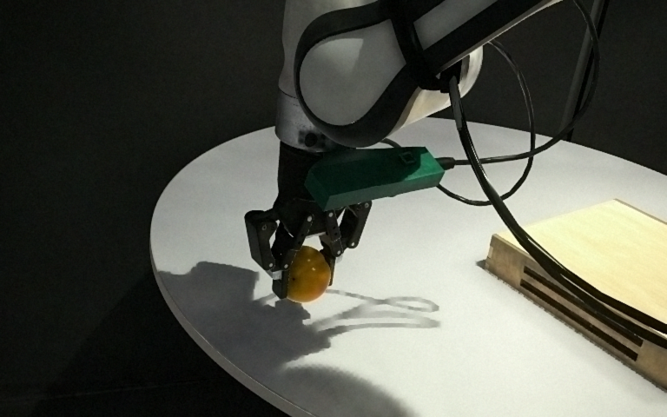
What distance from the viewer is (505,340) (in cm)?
82.6

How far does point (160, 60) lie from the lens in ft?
4.602

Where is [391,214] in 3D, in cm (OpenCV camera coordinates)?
(8.9, 0.9, 108.9)

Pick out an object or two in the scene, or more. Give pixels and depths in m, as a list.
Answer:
- round yellow-orange fruit (314, 266): 0.735 m

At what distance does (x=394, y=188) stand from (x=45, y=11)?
96.3 centimetres

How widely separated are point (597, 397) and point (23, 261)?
4.027 ft

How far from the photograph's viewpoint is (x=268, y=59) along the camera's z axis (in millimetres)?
1460

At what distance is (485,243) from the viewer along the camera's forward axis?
3.394 feet

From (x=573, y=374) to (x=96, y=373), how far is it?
4.159ft

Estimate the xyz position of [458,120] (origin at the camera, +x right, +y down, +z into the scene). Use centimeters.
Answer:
(8.3, -5.9, 47.1)

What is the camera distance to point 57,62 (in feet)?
4.442

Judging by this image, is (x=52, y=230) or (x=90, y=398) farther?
(x=90, y=398)

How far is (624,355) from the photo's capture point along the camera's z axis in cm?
80.9

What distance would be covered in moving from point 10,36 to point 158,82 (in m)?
0.279

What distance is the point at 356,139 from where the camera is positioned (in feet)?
1.694

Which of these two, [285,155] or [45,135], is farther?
[45,135]

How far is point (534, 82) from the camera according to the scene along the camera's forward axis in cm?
165.4

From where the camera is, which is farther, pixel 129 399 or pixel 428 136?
pixel 129 399
